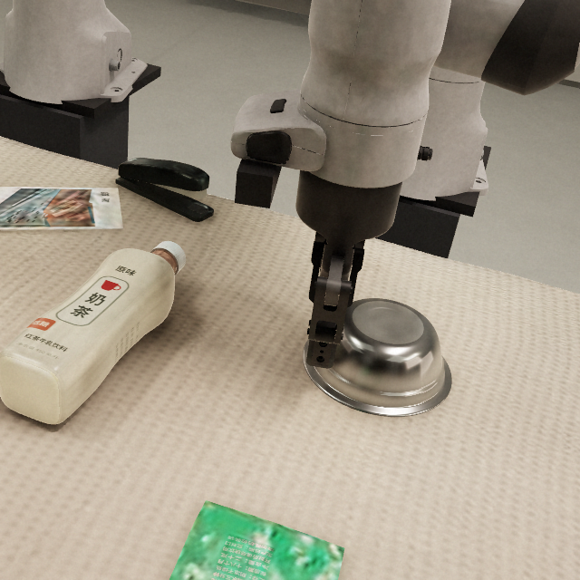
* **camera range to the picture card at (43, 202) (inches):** 33.2
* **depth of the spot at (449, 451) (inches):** 24.2
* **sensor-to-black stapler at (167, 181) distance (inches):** 33.6
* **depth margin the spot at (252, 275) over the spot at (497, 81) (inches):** 8.6
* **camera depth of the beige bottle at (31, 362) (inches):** 21.8
